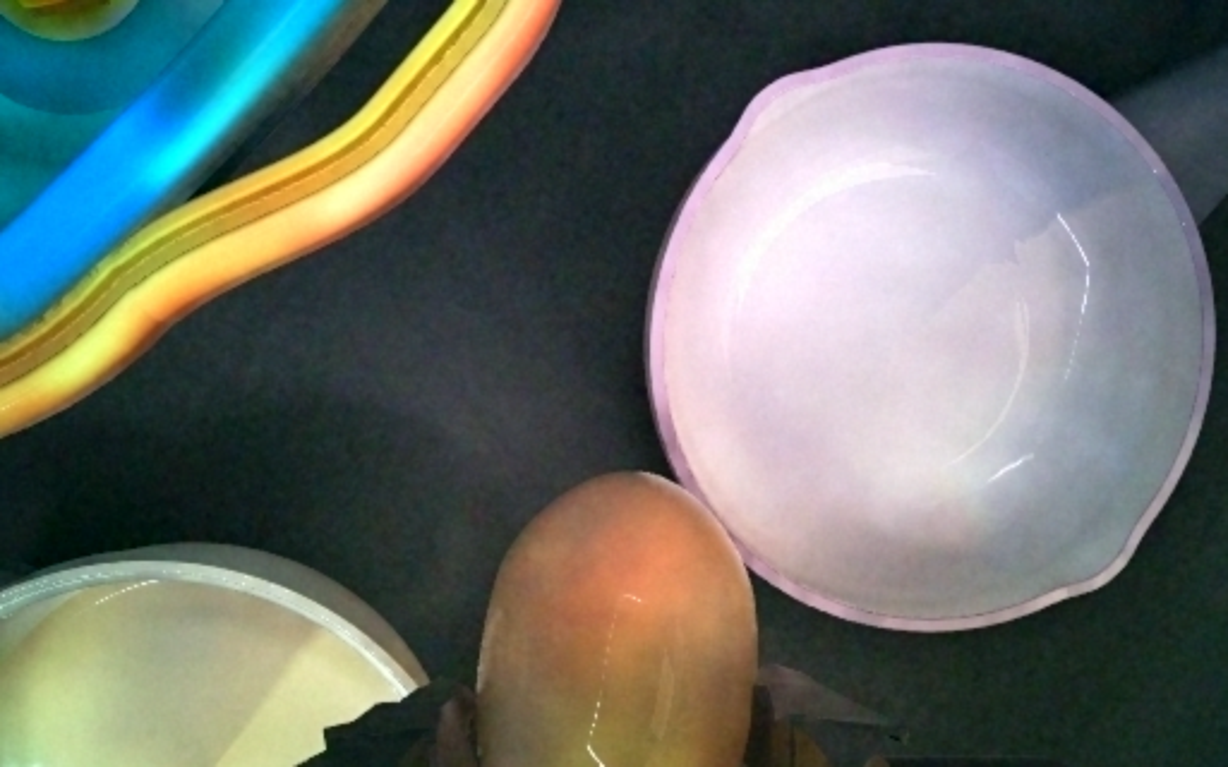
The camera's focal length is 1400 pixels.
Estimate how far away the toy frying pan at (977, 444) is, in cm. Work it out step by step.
Actual size ≈ 11.7 cm
Edge pixels: (935, 43), (935, 630)
Size in pixels = 630 − 43 = 587 px
Depth = focal length × actual size ÷ size in pixels = 1400 × 11.7 ÷ 587 = 27.9 cm
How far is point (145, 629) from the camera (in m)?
0.293
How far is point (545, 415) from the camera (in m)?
0.302
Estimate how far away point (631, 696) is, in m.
0.188
